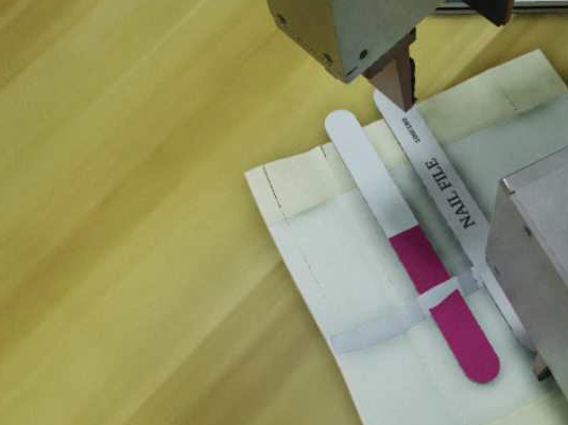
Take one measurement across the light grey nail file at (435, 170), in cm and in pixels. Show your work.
Actual span ≈ 2.0 cm
Edge pixels: (420, 180), (449, 163)
Span in pixels = √((449 − 420)² + (180 − 163)²) = 34 px
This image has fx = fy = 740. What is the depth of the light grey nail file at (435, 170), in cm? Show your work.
Depth = focal length × actual span ÷ span in pixels = 740 × 2.0 ÷ 34 = 43.5 cm
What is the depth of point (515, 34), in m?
0.450
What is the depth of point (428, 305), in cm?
39.0
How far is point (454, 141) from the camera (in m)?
0.426
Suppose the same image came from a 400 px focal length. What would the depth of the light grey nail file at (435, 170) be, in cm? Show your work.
Depth = focal length × actual span ÷ span in pixels = 400 × 2.0 ÷ 34 = 23.5 cm
